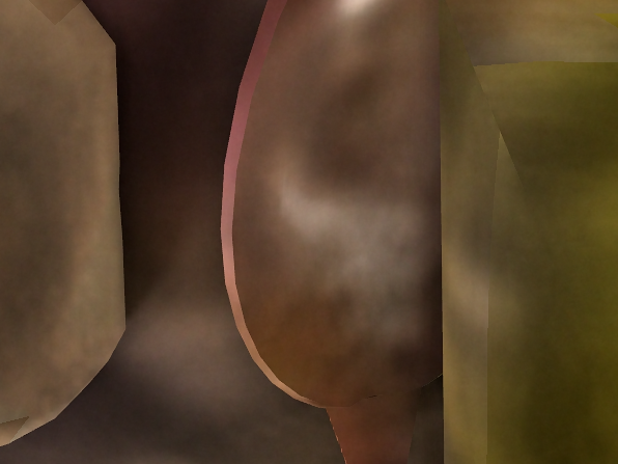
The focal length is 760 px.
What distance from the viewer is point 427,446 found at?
10.1 cm

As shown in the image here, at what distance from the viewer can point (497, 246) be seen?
0.203ft

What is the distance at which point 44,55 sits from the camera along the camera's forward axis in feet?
0.200

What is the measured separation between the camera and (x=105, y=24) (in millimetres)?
70

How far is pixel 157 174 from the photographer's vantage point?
0.253ft

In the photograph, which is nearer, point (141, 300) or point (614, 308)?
point (614, 308)

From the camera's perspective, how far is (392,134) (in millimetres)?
68

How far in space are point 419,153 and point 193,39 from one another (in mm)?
23

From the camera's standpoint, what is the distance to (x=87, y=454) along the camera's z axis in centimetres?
10.1

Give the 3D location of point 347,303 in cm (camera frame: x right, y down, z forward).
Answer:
(0.4, 0.8, 8.2)

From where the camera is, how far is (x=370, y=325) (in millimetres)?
85

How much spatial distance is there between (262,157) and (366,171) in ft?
0.050

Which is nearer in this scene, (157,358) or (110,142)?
(110,142)

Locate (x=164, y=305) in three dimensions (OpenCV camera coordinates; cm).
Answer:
(-1.7, 0.8, 8.8)

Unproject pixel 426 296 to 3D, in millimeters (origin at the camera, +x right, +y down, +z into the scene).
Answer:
(13, 7, 84)

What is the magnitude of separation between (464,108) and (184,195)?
3.3 cm

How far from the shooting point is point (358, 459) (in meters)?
0.091

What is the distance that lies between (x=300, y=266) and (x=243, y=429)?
0.033 meters

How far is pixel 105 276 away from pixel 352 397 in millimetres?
31

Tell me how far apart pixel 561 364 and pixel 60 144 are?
48mm

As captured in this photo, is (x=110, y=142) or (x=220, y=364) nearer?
(x=110, y=142)
